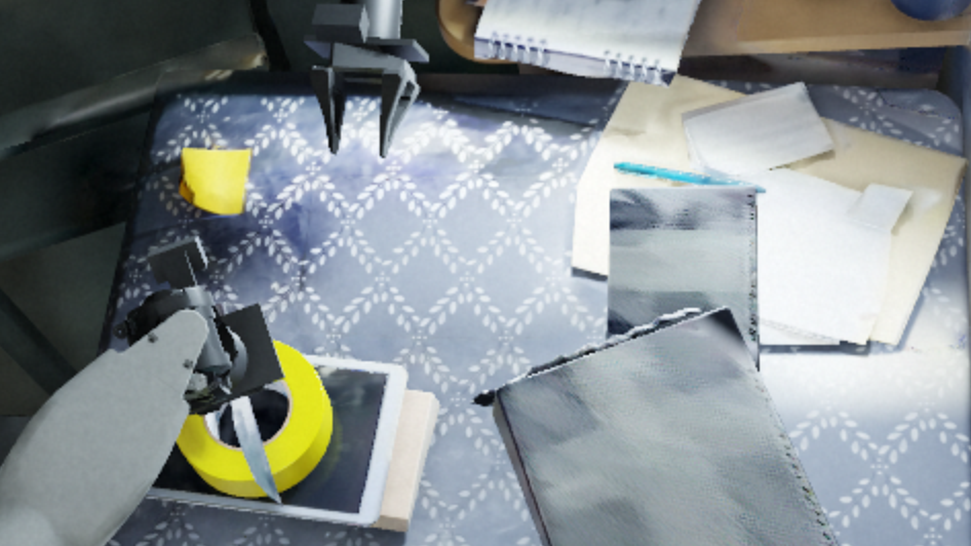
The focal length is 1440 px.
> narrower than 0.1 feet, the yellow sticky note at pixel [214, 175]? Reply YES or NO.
NO
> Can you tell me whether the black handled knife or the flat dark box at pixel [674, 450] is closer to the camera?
the flat dark box
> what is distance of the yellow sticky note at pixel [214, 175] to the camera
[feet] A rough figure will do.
5 feet, roughly.
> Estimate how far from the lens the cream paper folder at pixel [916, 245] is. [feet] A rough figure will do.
Somewhere near 4 feet.
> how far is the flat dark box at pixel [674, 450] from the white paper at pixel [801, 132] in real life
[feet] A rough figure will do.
Roughly 2 feet in a straight line.
